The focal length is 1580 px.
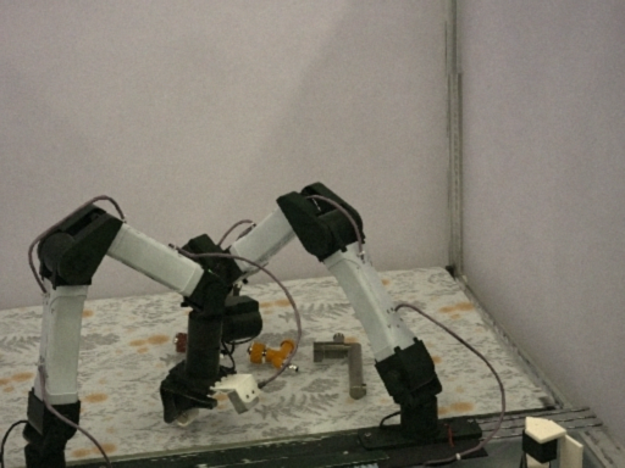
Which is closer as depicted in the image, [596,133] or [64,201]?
[596,133]

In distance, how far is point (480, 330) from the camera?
3.039 m

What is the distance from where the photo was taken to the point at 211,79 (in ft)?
10.380

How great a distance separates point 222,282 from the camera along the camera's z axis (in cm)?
255.7

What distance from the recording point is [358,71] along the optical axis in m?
3.217

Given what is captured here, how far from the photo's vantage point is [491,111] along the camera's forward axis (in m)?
3.064

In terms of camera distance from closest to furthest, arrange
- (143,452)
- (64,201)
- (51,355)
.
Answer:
(51,355)
(143,452)
(64,201)

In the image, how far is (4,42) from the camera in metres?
3.060

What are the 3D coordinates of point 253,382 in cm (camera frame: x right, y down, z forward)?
(-9.8, 24.5, 260.7)

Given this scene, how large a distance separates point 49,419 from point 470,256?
3.788 feet

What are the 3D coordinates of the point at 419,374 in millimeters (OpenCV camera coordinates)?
(174, 230, 2573)

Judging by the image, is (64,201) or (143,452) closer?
(143,452)

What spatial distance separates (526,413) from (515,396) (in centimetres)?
6.9

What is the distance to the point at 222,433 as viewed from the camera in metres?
2.678

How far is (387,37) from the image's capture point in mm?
3205

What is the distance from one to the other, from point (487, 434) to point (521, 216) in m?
0.497

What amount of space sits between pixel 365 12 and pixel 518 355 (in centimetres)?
75.5
